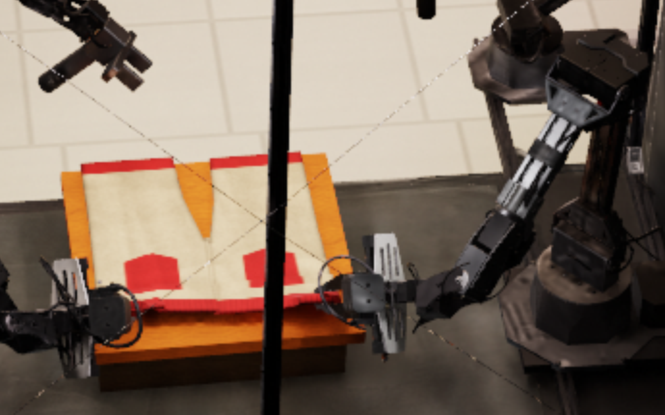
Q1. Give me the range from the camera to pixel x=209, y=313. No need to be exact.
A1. 14 ft.

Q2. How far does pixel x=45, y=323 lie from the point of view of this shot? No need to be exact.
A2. 14 ft.

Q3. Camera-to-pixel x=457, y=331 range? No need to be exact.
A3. 15 ft.

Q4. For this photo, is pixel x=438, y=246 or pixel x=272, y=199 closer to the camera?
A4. Pixel x=272, y=199.

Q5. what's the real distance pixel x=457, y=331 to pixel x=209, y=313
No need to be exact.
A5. 1 ft.

